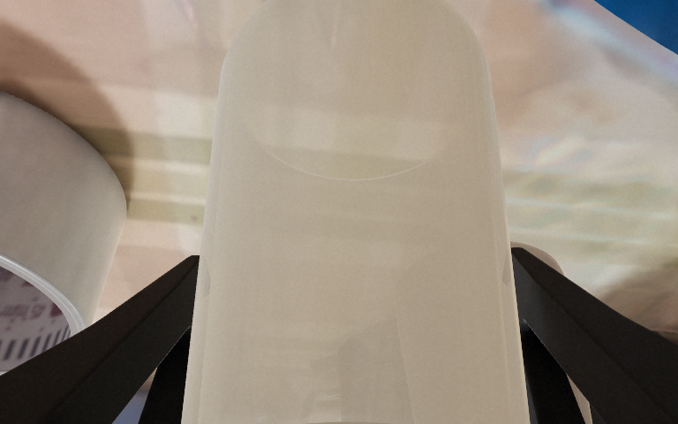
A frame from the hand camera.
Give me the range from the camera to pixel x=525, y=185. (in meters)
0.183

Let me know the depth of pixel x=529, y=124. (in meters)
0.163

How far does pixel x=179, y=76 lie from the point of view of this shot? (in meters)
0.151

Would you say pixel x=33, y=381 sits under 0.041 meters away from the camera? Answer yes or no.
No.

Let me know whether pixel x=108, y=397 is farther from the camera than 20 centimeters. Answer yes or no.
No.

